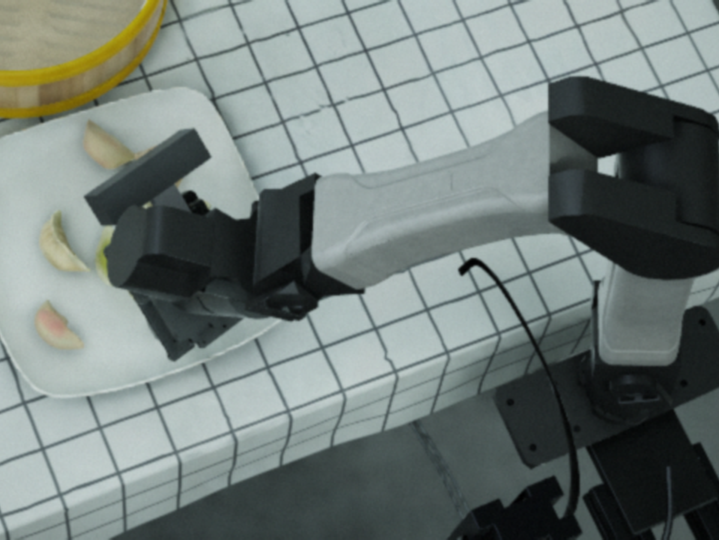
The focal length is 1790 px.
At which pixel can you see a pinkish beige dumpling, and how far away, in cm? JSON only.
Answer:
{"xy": [45, 326], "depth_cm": 138.7}

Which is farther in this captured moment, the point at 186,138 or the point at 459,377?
the point at 459,377

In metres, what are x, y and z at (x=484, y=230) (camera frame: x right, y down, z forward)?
(0.077, -0.024, 1.100)

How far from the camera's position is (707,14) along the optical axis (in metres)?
1.615

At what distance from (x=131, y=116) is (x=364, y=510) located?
0.834 metres

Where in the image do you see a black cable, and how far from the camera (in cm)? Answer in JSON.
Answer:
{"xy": [468, 264], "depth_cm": 89.1}

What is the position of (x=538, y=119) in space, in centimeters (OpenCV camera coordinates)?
(10.6, -8.9, 106.4)

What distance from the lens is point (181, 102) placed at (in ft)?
4.870

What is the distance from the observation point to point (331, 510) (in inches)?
85.42

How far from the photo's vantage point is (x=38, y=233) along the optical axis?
4.718 feet

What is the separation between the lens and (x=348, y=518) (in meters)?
2.169

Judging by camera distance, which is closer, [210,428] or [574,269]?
[210,428]

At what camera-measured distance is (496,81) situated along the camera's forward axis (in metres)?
1.558

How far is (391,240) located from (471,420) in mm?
1143

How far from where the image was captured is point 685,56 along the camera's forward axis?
1.596 m

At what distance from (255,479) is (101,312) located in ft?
2.575

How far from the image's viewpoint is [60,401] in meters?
1.397

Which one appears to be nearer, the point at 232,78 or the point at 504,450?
the point at 232,78

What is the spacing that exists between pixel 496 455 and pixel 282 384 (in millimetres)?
843
